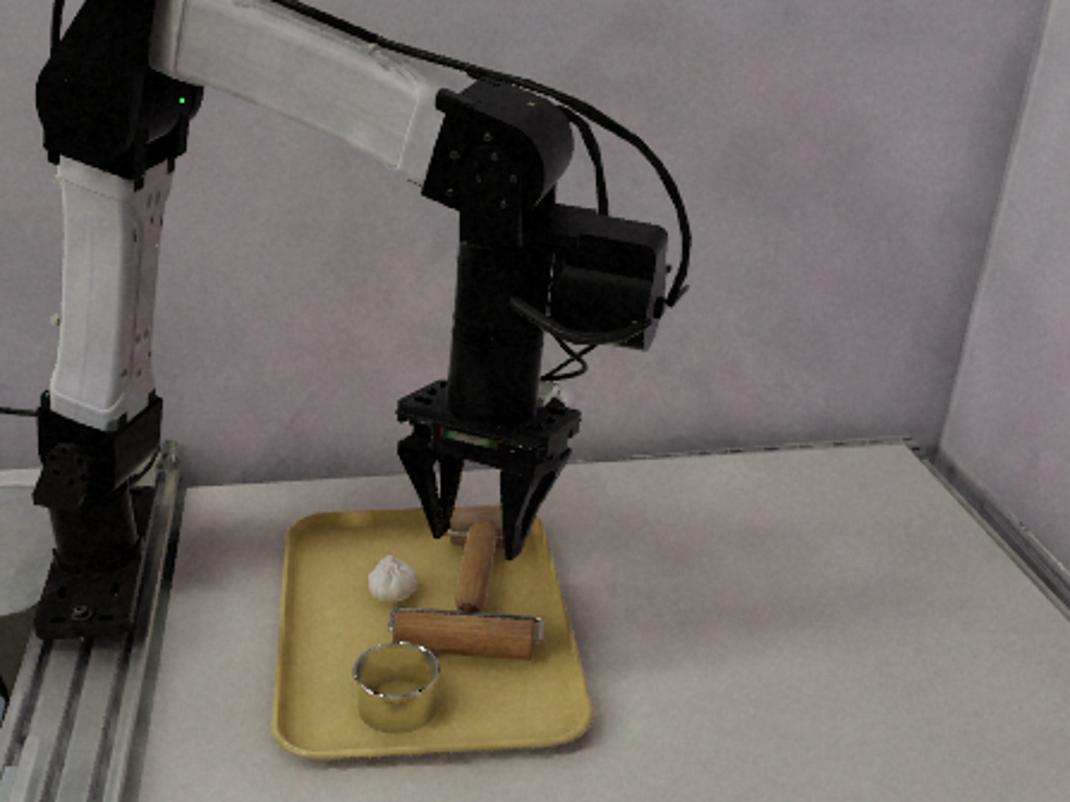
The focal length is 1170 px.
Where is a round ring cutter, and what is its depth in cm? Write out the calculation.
Position in the image: (424, 673)
Opposite edges: (391, 641), (406, 732)
Size in pixels = sqrt((406 - 391)^2 + (732 - 641)^2) = 92 px
Actual size: about 6.8 cm
Distance from the camera = focal length * actual size / size in pixels = 1170 * 6.8 / 92 = 86.5 cm
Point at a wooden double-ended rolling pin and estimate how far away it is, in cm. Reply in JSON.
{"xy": [479, 544], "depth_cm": 93.7}
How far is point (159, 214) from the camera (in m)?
0.769
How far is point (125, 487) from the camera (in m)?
0.910
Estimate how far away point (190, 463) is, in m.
1.115
